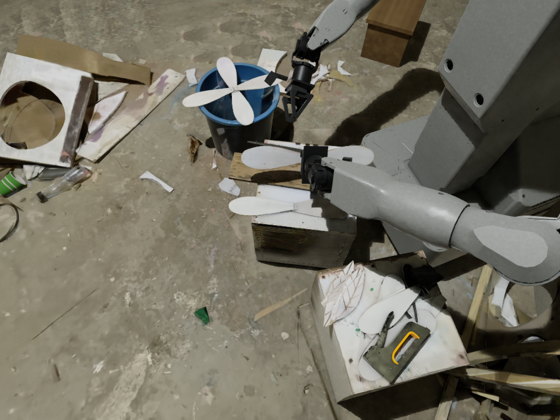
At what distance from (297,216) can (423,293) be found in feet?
1.340

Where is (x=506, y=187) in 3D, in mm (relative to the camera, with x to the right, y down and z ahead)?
(693, -70, 1164)

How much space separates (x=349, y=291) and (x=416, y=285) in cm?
18.4

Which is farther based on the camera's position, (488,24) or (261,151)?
(261,151)

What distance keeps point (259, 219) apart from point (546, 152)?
2.905 ft

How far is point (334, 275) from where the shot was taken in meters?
1.057

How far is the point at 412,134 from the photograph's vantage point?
139.4 centimetres

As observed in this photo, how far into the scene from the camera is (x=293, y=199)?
115.9cm

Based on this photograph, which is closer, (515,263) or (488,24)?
(515,263)

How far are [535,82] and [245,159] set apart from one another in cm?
71.6

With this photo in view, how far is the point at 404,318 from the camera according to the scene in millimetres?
996

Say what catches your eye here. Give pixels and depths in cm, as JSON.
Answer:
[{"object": "white fan blades", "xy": [228, 73], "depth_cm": 146.3}, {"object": "large box", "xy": [339, 358], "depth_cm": 99.8}, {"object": "white fan blade", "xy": [271, 154], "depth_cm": 109.2}]

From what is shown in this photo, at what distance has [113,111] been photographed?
1.725 meters

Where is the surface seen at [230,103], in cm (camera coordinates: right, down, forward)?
(-21.4, -46.2, 163.9)

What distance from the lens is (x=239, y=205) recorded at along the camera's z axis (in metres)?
1.138

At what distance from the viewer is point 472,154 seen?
1027mm

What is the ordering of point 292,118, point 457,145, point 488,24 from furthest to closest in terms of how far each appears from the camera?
point 292,118 > point 457,145 > point 488,24

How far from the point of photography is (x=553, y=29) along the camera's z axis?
2.225 ft
